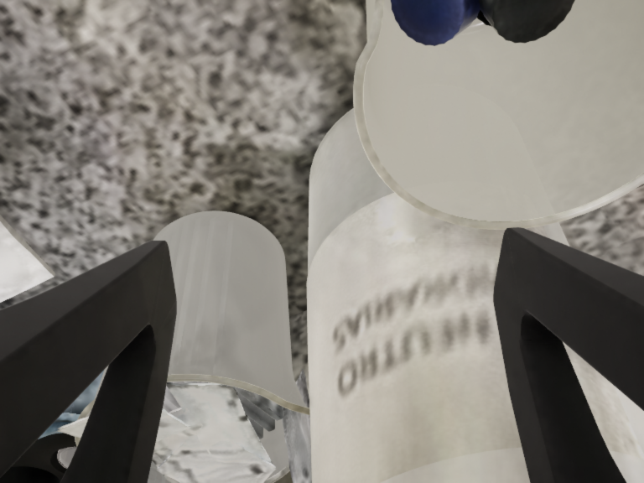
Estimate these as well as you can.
Q1. Give me the range from the camera to the surface at [443, 464].
A1. 127 millimeters

Q2. If you measured straight from the packet located at [213, 403] to the surface at [243, 140] with a ruler, what would you get?
A2. 99 millimeters

Q3. distance from the surface at [443, 464] to the surface at [38, 116]?
A3. 193 millimeters

Q4. Along the viewing direction, how far away is the packet located at [213, 403]?
A4. 215 millimeters

Q5. camera to the surface at [372, 181] distance pls
A5. 199 millimeters

Q6. I want to know how far the surface at [243, 140] is from the camera.
A6. 252 millimeters

